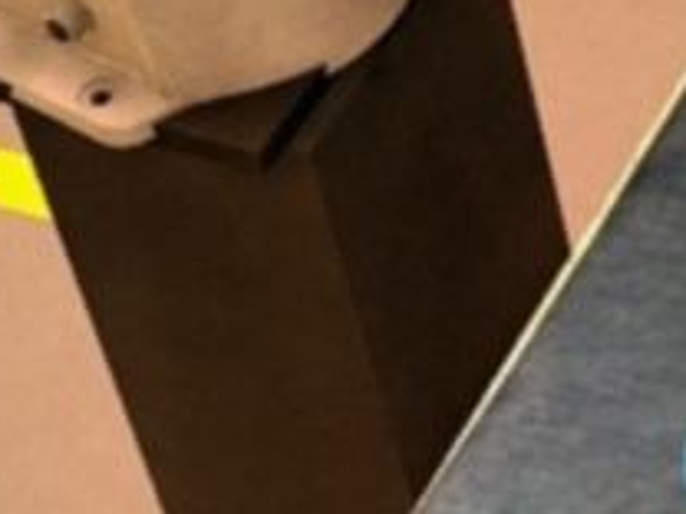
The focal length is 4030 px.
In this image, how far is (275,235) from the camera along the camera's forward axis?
1528 mm

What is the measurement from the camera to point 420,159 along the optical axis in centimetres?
155.2

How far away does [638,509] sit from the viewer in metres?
1.328

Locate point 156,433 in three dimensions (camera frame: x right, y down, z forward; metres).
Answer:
(-0.077, 0.073, 1.685)

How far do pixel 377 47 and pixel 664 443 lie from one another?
0.234 m

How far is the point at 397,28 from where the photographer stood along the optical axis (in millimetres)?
1512

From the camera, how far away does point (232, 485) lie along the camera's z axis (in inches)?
66.36

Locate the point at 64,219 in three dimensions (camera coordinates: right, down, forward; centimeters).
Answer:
(-11.0, -1.5, 159.7)

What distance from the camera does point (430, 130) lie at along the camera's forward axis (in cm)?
155.3

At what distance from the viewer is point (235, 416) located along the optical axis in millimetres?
1642

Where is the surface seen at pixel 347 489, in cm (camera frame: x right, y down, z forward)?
(0.2, 9.4, 163.9)

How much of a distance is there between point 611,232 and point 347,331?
0.168m

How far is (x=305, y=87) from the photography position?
1.483 meters

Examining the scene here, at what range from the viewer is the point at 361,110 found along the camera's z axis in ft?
4.927
